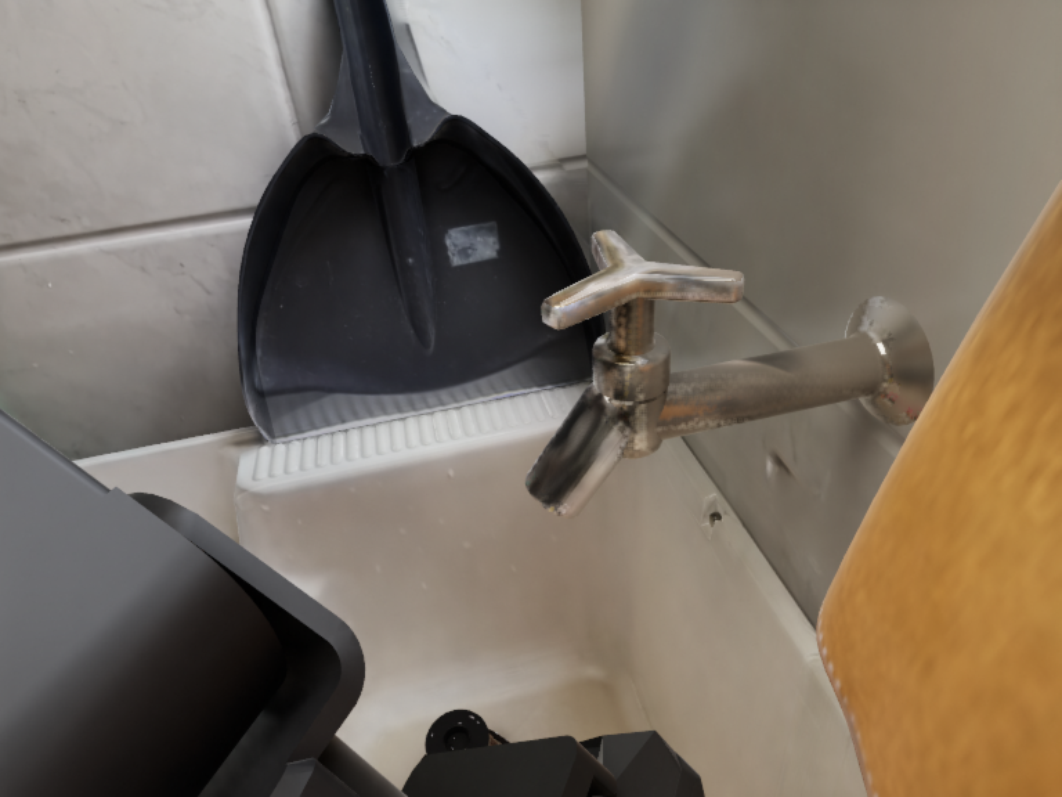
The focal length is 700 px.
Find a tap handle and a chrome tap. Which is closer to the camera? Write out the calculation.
Tap handle: at (624, 281), depth ≈ 18.9 cm
Chrome tap: at (635, 419), depth ≈ 21.1 cm
Compare the depths: 18.9 < 21.1
Closer: tap handle
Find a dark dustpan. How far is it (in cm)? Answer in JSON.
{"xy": [385, 258], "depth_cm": 49.4}
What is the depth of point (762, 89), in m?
0.276
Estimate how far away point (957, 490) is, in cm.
10.9
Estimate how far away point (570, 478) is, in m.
0.219
